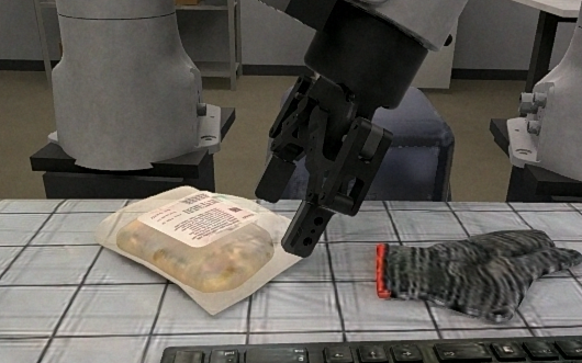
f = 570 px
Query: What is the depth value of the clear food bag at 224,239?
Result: approx. 38.5 centimetres
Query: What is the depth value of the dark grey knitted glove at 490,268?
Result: approx. 40.0 centimetres
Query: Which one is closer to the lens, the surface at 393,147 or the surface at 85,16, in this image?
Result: the surface at 85,16
